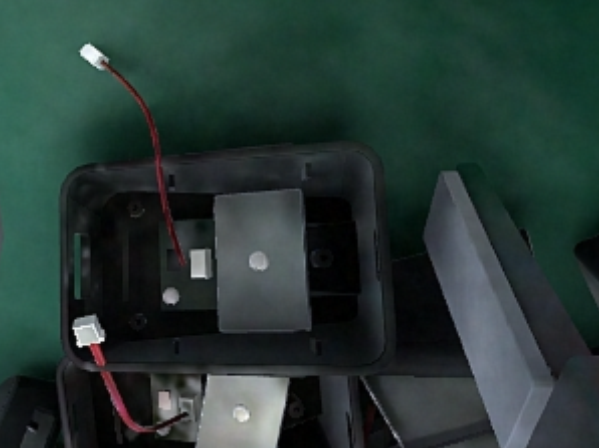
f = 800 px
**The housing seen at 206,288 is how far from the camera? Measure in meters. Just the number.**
0.169

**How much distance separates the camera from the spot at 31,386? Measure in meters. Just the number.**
0.207

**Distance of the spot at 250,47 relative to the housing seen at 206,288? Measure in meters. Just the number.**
0.051

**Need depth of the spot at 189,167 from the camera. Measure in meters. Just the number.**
0.157

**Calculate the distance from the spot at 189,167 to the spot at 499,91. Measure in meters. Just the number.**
0.066

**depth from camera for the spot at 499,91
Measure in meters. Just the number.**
0.172

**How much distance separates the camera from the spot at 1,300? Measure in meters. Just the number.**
0.197

